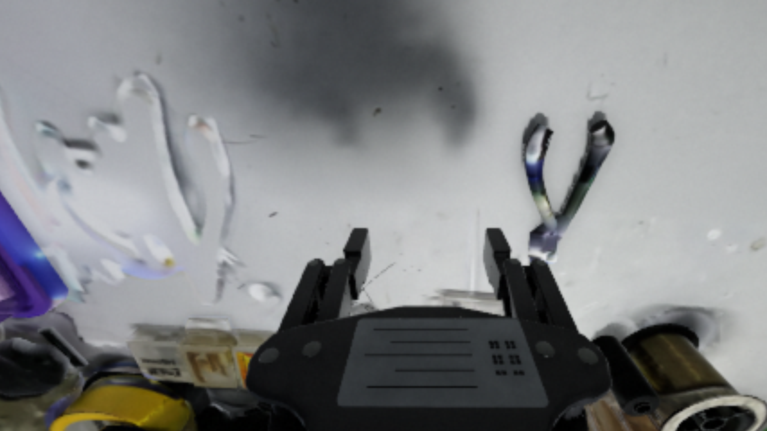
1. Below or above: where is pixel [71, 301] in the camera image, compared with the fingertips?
Below.
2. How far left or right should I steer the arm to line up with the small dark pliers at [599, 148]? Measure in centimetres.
10.6cm right.
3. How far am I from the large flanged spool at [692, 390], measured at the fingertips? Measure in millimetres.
Approximately 248mm.
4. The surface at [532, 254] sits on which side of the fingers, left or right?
Right.
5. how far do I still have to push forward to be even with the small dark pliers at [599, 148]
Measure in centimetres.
Approximately 5.8cm.
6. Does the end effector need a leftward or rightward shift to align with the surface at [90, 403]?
Left.
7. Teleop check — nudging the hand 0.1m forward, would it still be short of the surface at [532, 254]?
No.
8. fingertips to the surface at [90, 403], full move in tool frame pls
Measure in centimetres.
27.6cm left, 17.0cm down, 2.3cm forward.
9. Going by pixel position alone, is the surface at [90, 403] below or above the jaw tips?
Below.
